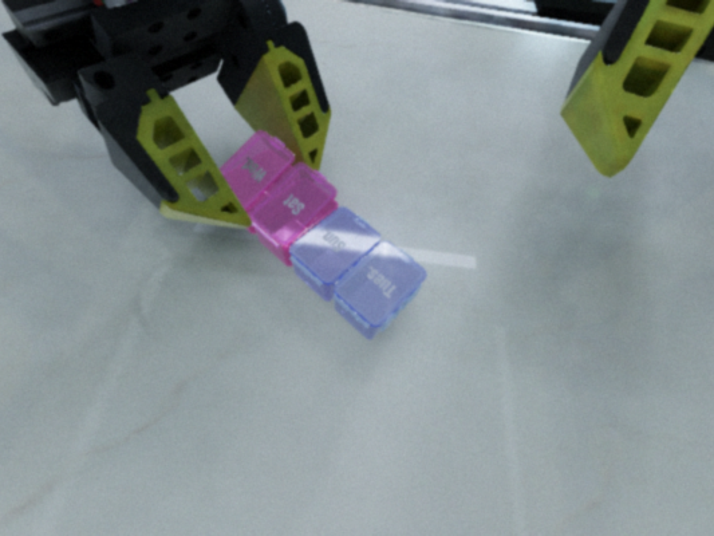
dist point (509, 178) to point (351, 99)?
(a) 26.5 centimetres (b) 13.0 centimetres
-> b
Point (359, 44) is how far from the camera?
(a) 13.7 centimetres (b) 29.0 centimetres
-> b
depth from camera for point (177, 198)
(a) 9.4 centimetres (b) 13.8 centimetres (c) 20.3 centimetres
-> b
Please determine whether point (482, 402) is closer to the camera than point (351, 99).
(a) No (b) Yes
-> b
